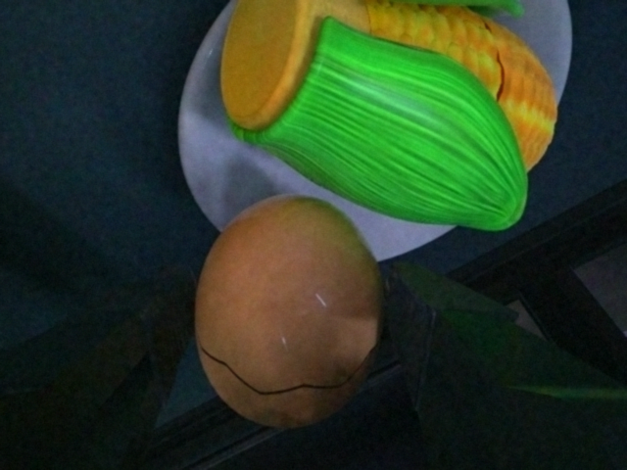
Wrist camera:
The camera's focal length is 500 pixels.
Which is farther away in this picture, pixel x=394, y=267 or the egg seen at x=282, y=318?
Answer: Pixel x=394, y=267.
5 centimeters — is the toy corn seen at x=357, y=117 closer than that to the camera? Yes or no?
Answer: No.
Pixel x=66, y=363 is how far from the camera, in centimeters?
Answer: About 6.9 centimeters.
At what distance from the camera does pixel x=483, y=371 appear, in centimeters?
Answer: About 6.7 centimeters.
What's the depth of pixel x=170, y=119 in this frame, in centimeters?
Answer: About 11.7 centimeters.
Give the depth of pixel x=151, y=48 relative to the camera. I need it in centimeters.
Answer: About 10.4 centimeters.
